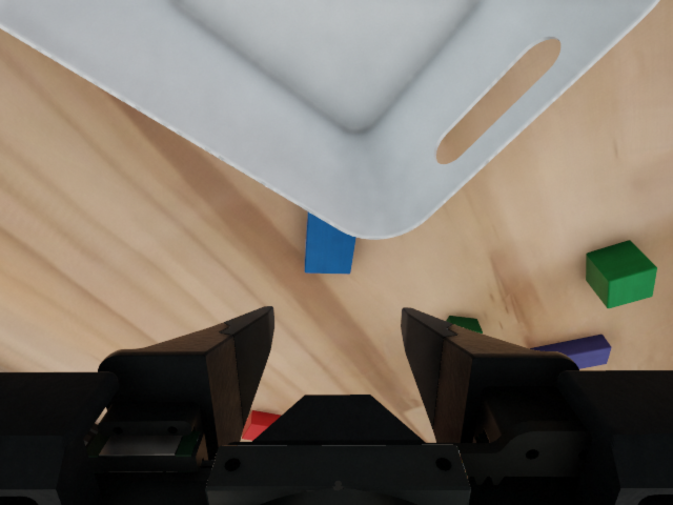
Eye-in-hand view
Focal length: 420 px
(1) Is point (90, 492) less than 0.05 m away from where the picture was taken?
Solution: No
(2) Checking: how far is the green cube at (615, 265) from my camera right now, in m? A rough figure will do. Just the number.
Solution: 0.28
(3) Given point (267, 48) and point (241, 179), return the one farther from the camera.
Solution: point (241, 179)
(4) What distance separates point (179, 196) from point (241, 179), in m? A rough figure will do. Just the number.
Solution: 0.04
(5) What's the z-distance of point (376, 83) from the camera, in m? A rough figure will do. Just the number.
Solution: 0.21
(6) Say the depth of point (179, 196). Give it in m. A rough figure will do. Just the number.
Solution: 0.25
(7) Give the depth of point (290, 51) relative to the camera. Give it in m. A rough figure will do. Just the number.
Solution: 0.20
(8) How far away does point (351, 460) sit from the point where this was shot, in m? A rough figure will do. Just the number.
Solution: 0.08
